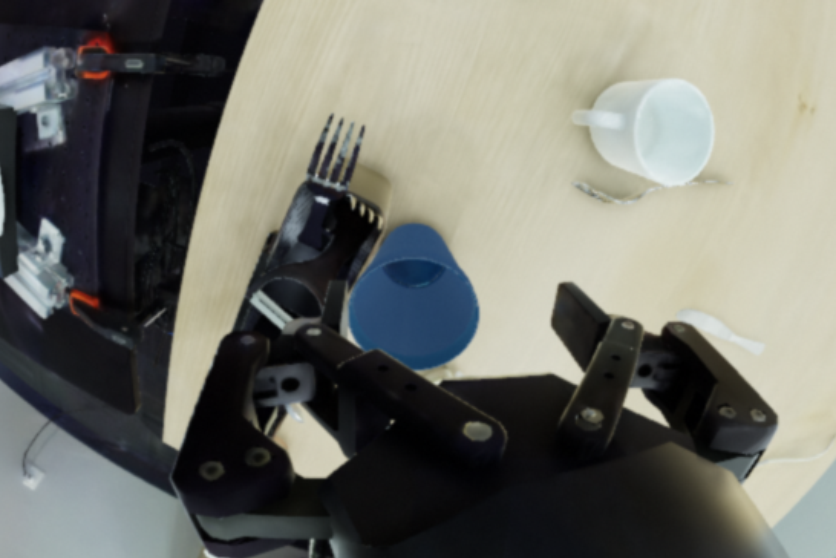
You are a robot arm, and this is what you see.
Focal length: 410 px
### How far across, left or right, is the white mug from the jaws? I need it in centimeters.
right 14 centimeters

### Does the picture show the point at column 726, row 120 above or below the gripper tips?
above

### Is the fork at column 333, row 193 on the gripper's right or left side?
left

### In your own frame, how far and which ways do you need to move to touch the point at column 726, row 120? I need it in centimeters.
right 32 centimeters, up 9 centimeters and forward 16 centimeters

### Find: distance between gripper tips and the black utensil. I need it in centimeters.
about 13 centimeters

